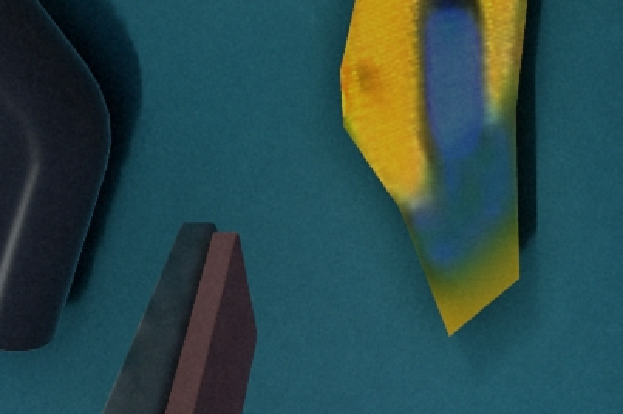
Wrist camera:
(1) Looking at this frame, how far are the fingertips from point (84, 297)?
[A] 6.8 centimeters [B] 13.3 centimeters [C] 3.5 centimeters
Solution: [B] 13.3 centimeters
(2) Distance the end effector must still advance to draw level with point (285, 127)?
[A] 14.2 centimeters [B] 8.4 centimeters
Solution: [B] 8.4 centimeters
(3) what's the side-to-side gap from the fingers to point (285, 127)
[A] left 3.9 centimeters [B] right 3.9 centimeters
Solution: [A] left 3.9 centimeters
